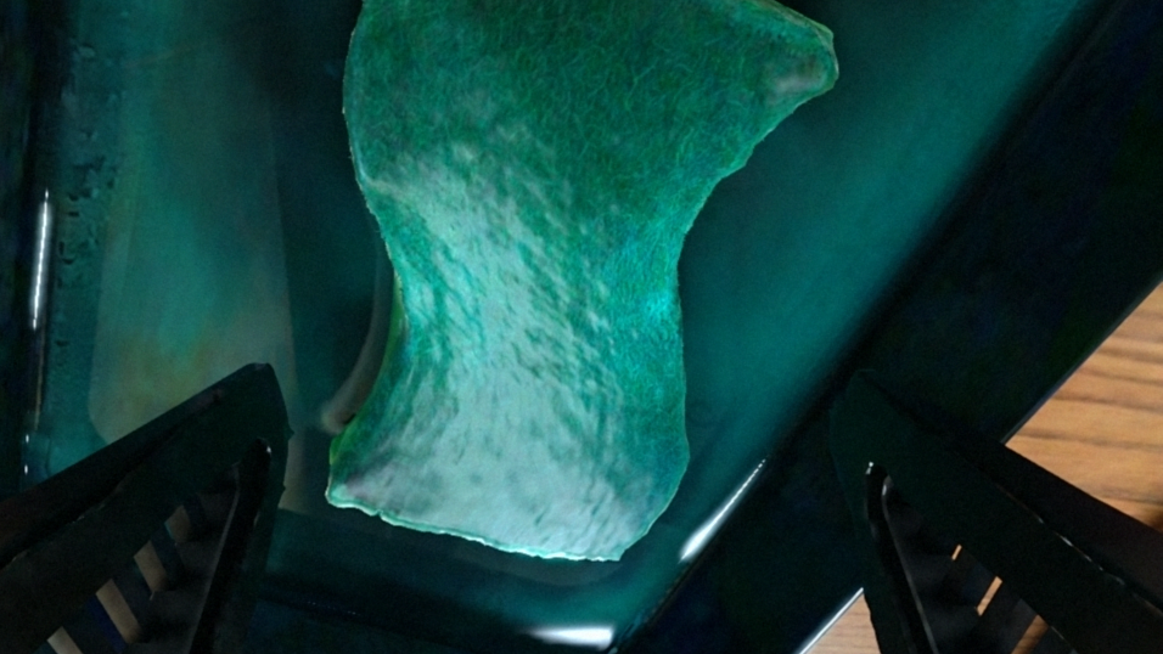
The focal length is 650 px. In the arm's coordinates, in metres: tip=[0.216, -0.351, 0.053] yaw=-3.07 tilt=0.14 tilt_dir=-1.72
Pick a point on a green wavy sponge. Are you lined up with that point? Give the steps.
Green wavy sponge: at (544, 251)
Spot straight below the gripper: (557, 328)
Error right in the image ~ -0.002 m
Error up in the image ~ 0.015 m
Image right, in the arm's axes = (cos(yaw), sin(yaw)) = (cos(-3.07), sin(-3.07)) = (-0.997, -0.072)
Image up, in the arm's axes = (-sin(yaw), cos(yaw)) = (0.072, -0.997)
Move = error right * image right + error up * image up = -0.002 * (-0.997, -0.072) + 0.015 * (0.072, -0.997) = (0.003, -0.015) m
Target = tip + move = (0.216, -0.351) + (0.003, -0.015) = (0.219, -0.366) m
Length of the move = sqrt(0.003**2 + (-0.015)**2) = 0.015 m
Lined up (within 0.02 m)? 0.015 < 0.02, so yes
